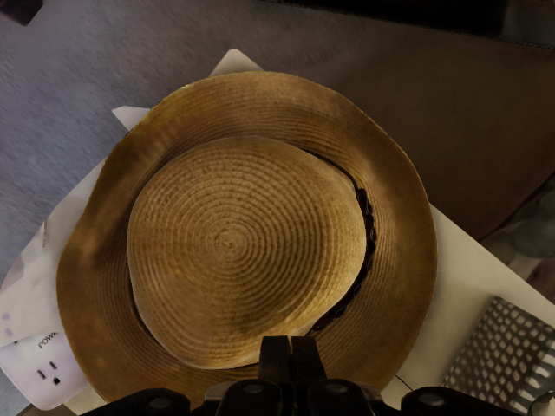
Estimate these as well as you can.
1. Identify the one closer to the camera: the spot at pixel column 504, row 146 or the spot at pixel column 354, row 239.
The spot at pixel column 354, row 239
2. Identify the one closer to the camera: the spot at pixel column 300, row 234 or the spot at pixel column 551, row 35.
The spot at pixel column 300, row 234
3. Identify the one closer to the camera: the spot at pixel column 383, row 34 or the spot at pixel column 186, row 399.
The spot at pixel column 186, row 399
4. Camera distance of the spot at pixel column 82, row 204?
About 48.9 cm
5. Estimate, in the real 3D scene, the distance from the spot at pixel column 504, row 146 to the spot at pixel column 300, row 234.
About 91.4 cm
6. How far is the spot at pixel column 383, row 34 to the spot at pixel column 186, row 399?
About 114.8 cm
